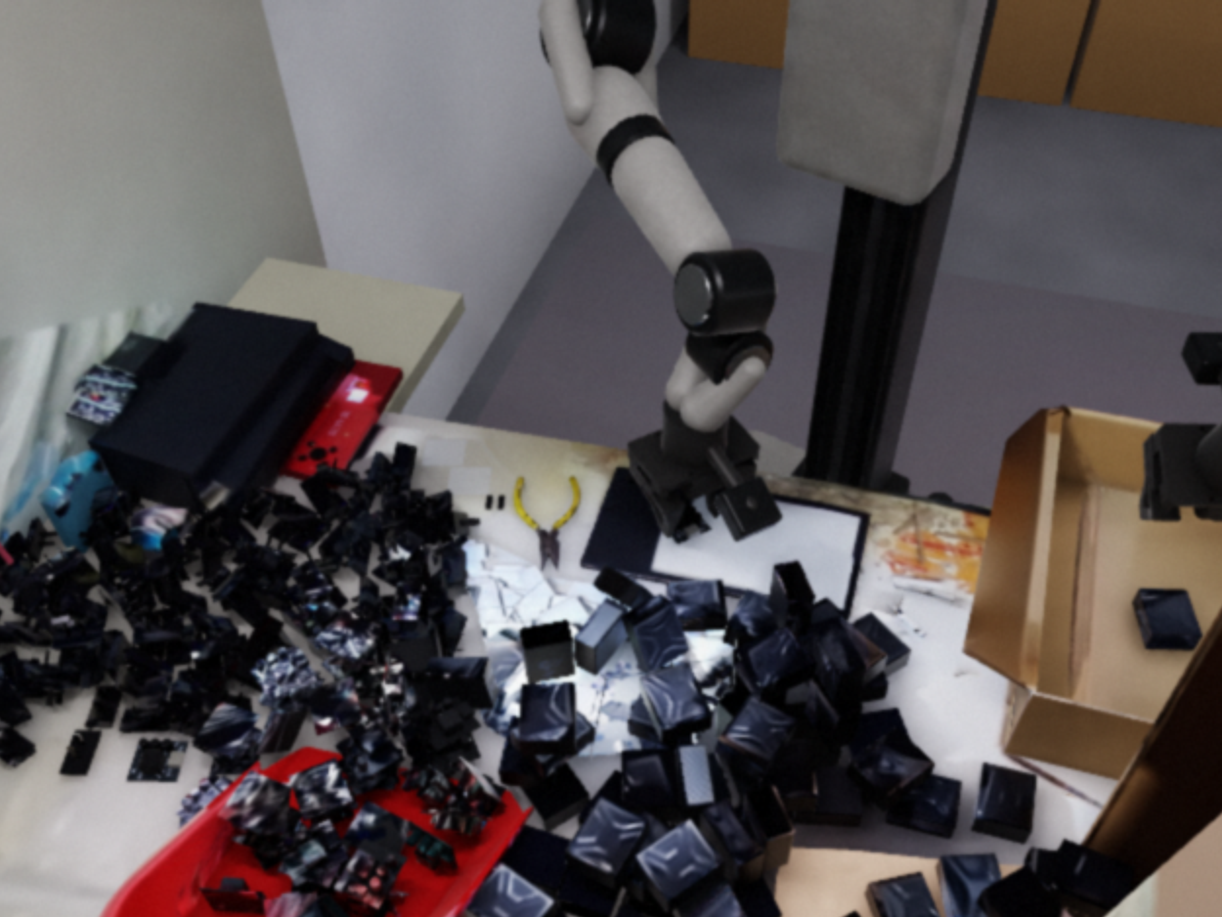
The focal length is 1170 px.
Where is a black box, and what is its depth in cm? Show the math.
Location: (202, 378)
Edge pixels: (140, 498), (263, 312)
Span in the image = sqrt((263 - 140)**2 + (498 - 312)**2) = 223 px
Real span ~ 23.5 cm
Distance from the camera = focal length * real span / span in the image = 1170 * 23.5 / 223 = 123.3 cm
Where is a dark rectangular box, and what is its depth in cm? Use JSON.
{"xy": [605, 622], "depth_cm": 99.7}
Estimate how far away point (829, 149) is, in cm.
116.8
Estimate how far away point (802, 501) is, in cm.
114.3
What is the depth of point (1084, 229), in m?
2.626
